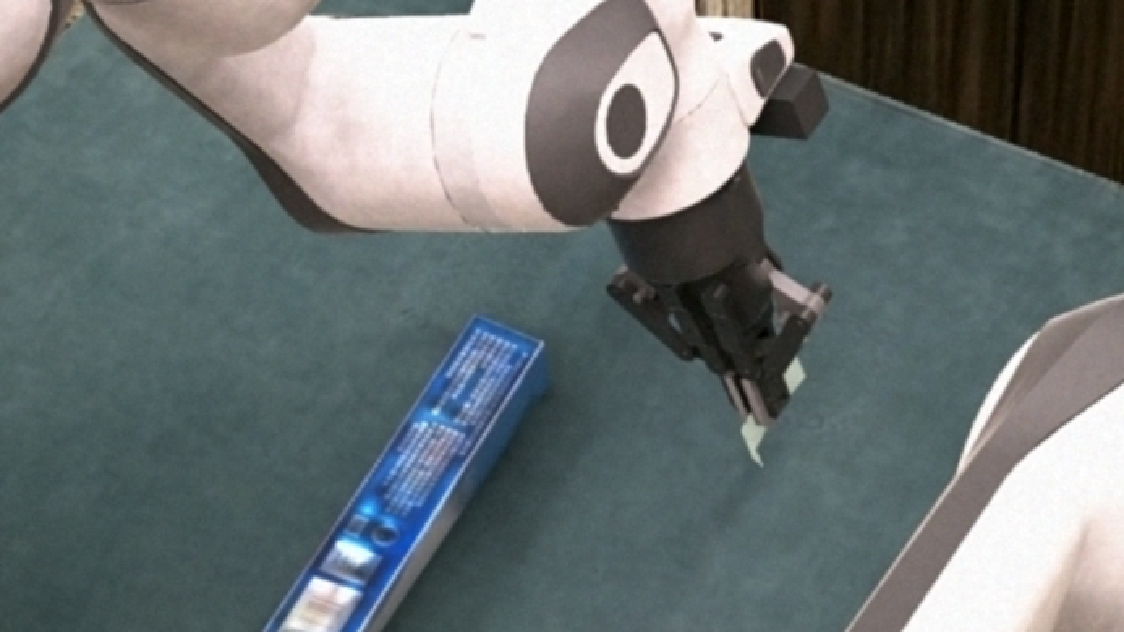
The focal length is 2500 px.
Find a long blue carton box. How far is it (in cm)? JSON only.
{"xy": [449, 409], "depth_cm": 136.7}
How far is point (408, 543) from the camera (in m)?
1.310
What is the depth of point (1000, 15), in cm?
214.2
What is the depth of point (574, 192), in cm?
105.4
